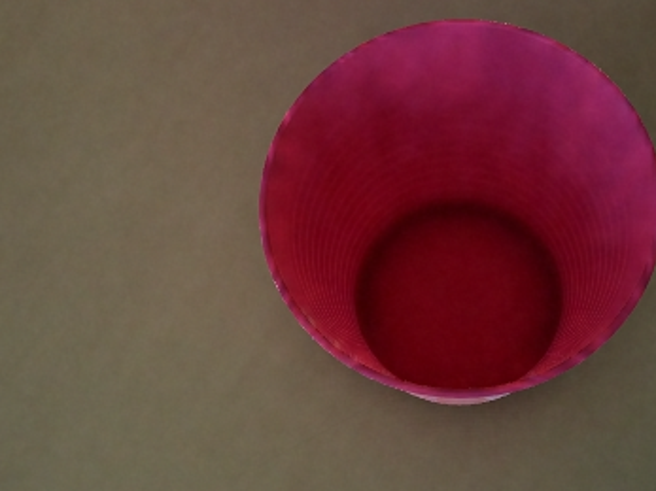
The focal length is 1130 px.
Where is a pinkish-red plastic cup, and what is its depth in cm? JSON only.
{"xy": [528, 223], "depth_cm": 28.8}
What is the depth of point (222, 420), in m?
0.293
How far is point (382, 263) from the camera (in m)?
0.296
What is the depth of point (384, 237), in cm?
29.6
